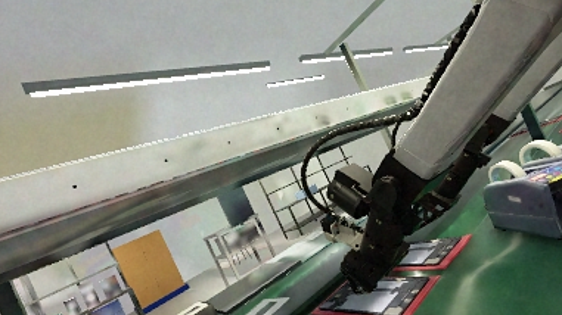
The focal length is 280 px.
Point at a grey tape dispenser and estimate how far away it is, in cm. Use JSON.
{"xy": [545, 200], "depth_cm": 57.2}
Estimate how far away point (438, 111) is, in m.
0.278
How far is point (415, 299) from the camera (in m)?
0.615
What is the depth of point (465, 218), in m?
0.945
